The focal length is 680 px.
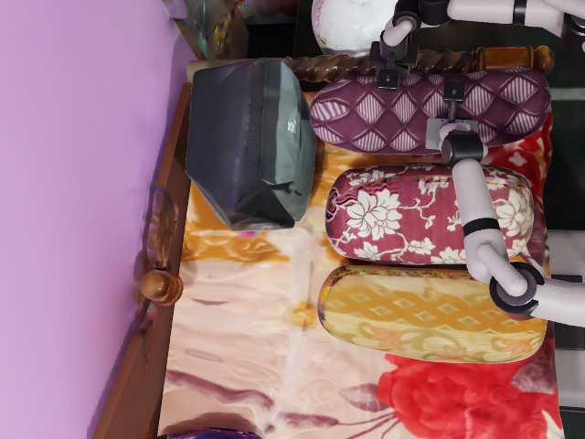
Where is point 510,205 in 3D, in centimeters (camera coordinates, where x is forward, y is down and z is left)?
(151.0, -3.1, -48.1)

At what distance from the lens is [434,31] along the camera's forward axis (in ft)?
7.801

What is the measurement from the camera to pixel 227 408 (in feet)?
5.473

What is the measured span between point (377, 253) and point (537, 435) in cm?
53.2

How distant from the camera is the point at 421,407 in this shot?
5.244 feet

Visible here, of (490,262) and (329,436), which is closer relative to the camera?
(490,262)

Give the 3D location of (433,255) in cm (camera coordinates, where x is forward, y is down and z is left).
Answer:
(158.4, 8.4, -32.7)

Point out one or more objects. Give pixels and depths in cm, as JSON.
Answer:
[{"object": "dark grey angular block", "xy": [272, 182], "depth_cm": 157.2}, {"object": "gold patterned bolster pillow", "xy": [457, 326], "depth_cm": 149.7}]

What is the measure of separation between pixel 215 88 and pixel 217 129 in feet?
0.377

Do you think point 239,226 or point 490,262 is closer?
point 490,262

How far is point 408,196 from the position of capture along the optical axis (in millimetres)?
1557

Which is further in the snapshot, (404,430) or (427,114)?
(404,430)

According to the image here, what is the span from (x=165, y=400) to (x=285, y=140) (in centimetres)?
70.9

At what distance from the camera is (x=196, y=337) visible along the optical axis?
174.2cm

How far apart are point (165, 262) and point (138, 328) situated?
0.190 metres

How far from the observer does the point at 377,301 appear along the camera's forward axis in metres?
1.540

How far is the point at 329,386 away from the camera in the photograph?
63.88 inches

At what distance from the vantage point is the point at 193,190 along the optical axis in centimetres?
187.7
